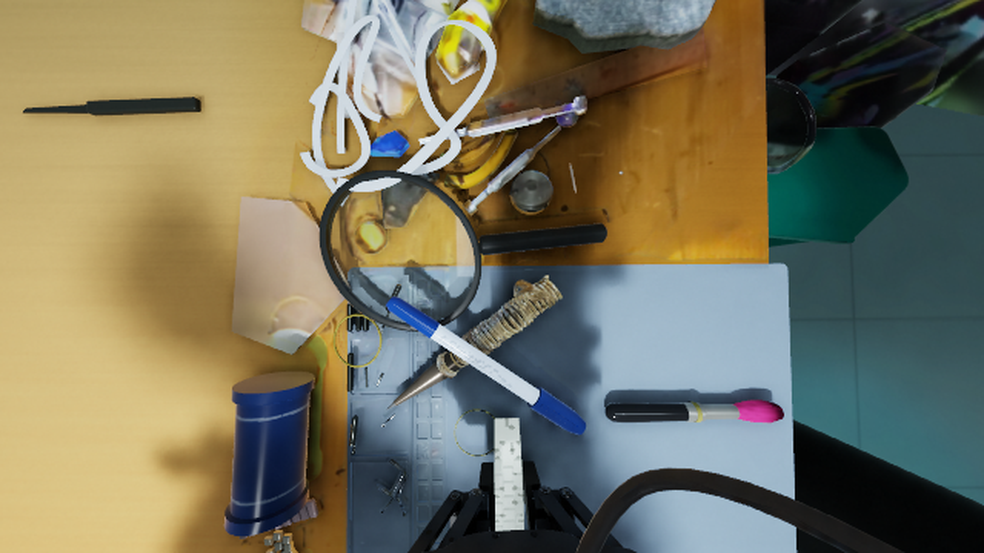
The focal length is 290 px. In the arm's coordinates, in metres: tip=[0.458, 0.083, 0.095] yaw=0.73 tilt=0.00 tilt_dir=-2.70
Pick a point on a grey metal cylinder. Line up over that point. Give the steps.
Grey metal cylinder: pixel (534, 183)
Spot straight below the gripper: (506, 457)
Error right in the picture ≈ 0.017 m
Error up in the picture ≈ 0.172 m
Picture right, in the arm's axes = (cos(yaw), sin(yaw)) = (cos(0.73), sin(0.73)) = (0.745, 0.667)
Picture up, in the arm's axes = (-sin(yaw), cos(yaw)) = (-0.667, 0.745)
Move = error right × picture right + error up × picture up = 0.017 × (0.745, 0.667) + 0.172 × (-0.667, 0.745) = (-0.102, 0.139) m
Target = tip + move = (0.458, 0.083) + (-0.102, 0.139) = (0.356, 0.222) m
Length of the move = √((-0.102)² + 0.139²) = 0.172 m
Already lined up (within 0.02 m)? 0.172 ≥ 0.02, so no
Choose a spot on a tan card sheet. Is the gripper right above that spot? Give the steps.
Tan card sheet: pixel (282, 266)
Spot straight below the gripper: (506, 457)
Error right in the picture ≈ -0.144 m
Error up in the picture ≈ 0.121 m
Picture right, in the arm's axes = (cos(yaw), sin(yaw)) = (cos(0.73), sin(0.73)) = (0.745, 0.667)
Picture up, in the arm's axes = (-sin(yaw), cos(yaw)) = (-0.667, 0.745)
Move = error right × picture right + error up × picture up = -0.144 × (0.745, 0.667) + 0.121 × (-0.667, 0.745) = (-0.188, -0.006) m
Target = tip + move = (0.458, 0.083) + (-0.188, -0.006) = (0.270, 0.077) m
Length of the move = √((-0.188)² + (-0.006)²) = 0.188 m
Lined up (within 0.02 m)? 0.188 ≥ 0.02, so no
